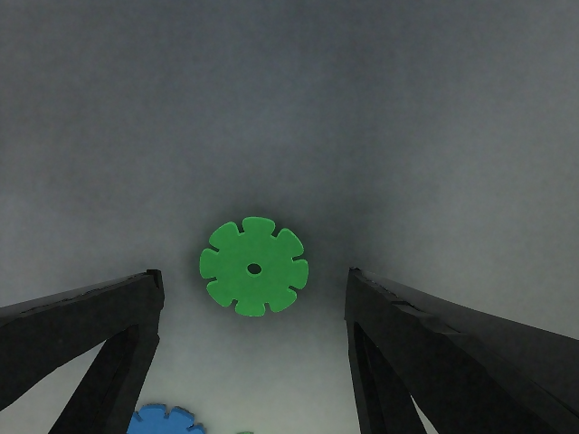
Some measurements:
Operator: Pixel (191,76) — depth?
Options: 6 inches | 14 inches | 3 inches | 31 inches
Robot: 3 inches
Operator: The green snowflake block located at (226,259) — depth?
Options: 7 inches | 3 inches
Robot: 3 inches
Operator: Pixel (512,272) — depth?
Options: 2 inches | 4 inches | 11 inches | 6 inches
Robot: 4 inches
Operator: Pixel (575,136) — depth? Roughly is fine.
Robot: 3 inches.
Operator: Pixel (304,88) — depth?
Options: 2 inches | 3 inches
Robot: 3 inches
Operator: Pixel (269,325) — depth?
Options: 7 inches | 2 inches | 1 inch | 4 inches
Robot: 4 inches
